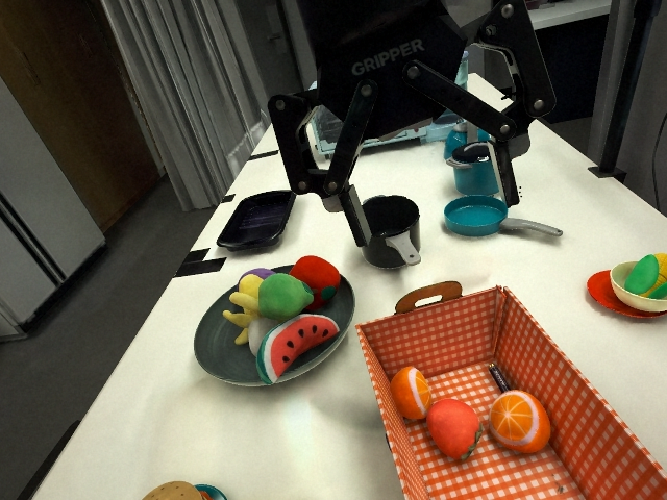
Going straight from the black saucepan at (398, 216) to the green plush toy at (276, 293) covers 0.314 meters.
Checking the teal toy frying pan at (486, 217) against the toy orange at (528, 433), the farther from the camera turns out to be the teal toy frying pan.
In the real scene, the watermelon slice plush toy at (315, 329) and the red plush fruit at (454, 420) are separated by 0.220 meters, point to point.
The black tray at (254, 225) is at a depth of 0.944 meters.
